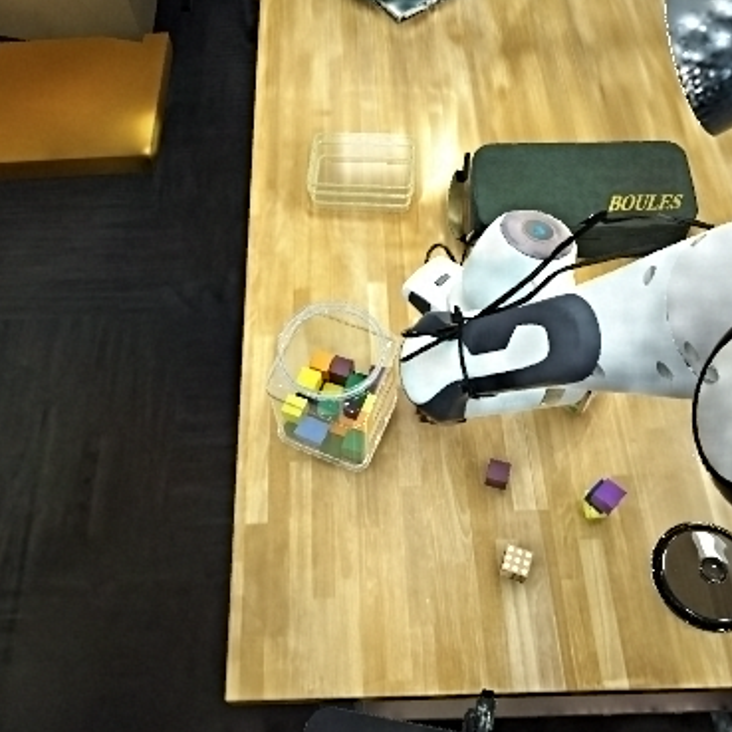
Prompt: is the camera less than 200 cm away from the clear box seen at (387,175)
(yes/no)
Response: yes

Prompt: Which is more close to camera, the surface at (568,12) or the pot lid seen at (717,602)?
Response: the pot lid seen at (717,602)

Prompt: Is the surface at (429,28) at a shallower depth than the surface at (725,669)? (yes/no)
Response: no

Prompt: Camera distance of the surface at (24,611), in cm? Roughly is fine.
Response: 167 cm

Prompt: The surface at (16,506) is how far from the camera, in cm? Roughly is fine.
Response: 178 cm

